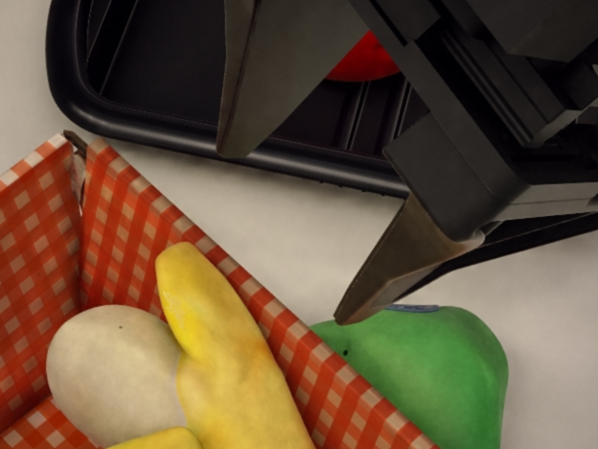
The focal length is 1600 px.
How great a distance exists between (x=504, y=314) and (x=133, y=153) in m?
0.164

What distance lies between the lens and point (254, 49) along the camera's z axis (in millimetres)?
353

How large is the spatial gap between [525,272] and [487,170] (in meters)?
0.365

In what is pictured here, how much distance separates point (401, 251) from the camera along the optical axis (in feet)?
1.094

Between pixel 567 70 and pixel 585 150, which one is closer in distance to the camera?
pixel 567 70

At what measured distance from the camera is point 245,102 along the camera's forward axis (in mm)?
374

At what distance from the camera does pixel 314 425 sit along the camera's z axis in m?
0.503

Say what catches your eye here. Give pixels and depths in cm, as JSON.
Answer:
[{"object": "yellow toy", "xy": [212, 361], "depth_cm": 47.7}]

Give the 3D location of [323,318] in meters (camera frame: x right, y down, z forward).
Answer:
(0.009, 0.036, 0.612)

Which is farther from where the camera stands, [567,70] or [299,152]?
[299,152]

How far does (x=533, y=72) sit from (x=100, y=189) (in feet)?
0.939

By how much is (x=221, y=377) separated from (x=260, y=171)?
0.612 ft

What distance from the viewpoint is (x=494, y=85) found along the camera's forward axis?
27.2 cm

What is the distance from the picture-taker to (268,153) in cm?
61.8

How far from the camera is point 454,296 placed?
2.029ft

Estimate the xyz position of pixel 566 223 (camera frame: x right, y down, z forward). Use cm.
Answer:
(6.0, 0.0, 36.1)

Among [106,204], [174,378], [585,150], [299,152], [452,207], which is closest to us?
[452,207]

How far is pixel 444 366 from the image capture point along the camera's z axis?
1.756ft
